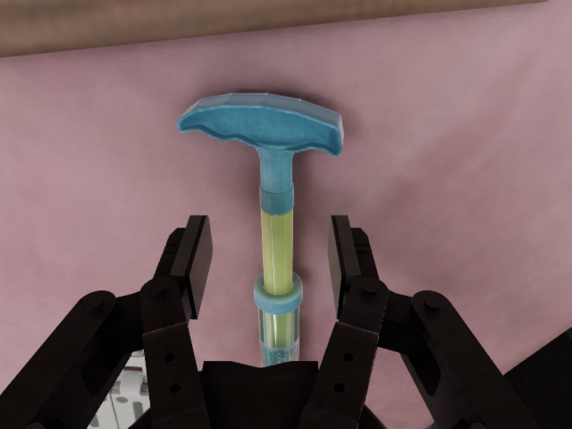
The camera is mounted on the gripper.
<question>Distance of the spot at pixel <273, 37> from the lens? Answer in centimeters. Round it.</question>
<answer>18 cm.</answer>
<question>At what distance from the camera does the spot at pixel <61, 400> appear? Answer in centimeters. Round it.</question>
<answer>11 cm.</answer>
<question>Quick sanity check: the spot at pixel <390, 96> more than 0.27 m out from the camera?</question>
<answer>No.</answer>
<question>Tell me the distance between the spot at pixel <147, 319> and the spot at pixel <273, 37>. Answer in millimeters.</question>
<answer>131 mm.</answer>
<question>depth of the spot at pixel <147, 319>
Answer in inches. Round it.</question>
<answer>5 in.</answer>
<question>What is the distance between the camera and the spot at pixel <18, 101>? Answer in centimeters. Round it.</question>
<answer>20 cm.</answer>
